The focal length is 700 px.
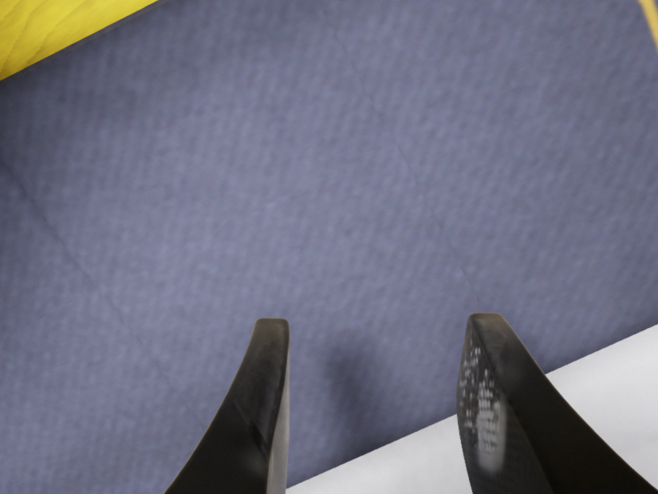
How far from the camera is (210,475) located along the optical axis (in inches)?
3.20

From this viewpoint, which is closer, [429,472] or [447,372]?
[447,372]

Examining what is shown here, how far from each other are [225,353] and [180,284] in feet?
0.069

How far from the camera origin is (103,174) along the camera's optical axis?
15.6 cm

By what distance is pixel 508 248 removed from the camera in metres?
0.162

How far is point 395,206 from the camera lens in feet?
0.520

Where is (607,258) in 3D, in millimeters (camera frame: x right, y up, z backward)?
(65, -3, -163)

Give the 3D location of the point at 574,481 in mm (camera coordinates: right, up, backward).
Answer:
(29, -28, -82)

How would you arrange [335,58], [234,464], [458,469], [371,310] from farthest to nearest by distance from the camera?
1. [458,469]
2. [371,310]
3. [335,58]
4. [234,464]

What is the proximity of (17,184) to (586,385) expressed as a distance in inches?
8.87

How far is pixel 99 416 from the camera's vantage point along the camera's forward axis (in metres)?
0.179

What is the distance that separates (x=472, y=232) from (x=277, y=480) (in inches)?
3.26

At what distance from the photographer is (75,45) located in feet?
0.481

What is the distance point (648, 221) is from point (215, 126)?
0.100m

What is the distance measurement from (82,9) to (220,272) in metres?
0.065

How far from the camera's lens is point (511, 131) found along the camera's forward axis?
15.2 centimetres

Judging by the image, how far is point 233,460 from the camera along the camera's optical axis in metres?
0.084

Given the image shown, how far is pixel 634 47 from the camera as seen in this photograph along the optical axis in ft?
0.479

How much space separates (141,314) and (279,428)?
0.082 metres

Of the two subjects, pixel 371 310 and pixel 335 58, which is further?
pixel 371 310

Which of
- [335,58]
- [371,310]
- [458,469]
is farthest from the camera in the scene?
[458,469]

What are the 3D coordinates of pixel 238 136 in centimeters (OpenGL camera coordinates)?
(-2.0, 2.4, -15.3)

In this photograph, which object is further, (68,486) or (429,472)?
(429,472)
